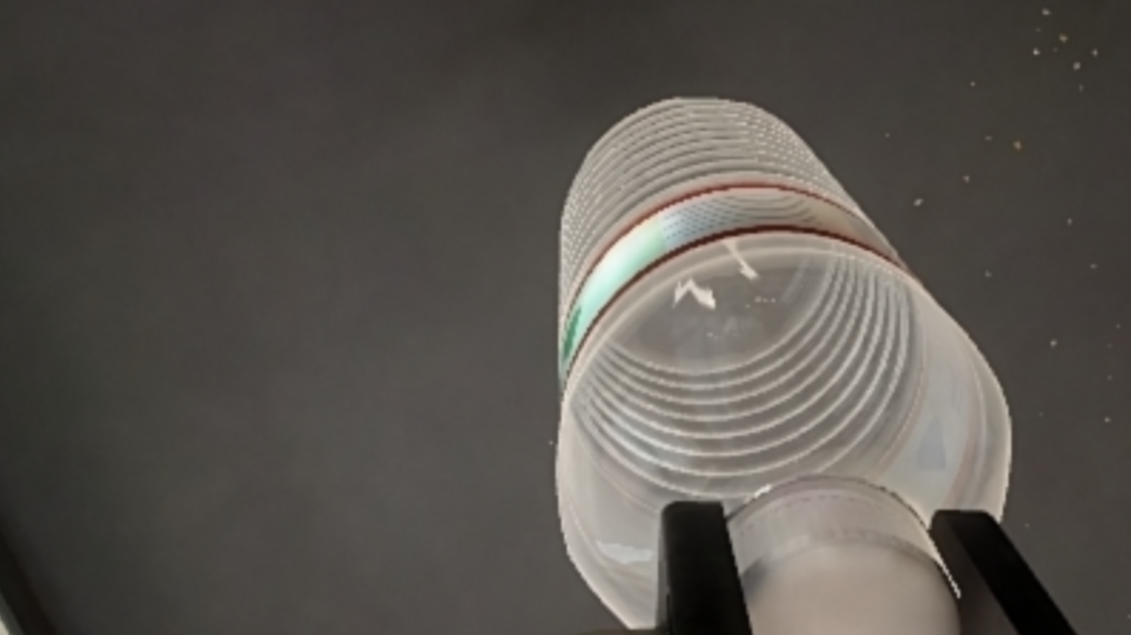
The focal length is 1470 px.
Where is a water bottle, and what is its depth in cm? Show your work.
Pixel: (742, 237)
Opposite edges: (558, 374), (965, 333)
Apparent size = √((965 - 558)² + (374 - 333)²) = 409 px
Physical size ≈ 5.7 cm
Distance = focal length × physical size / apparent size = 1470 × 5.7 / 409 = 20.5 cm
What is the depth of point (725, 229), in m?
0.205
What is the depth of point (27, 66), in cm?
37.5
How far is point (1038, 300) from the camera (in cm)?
40.2
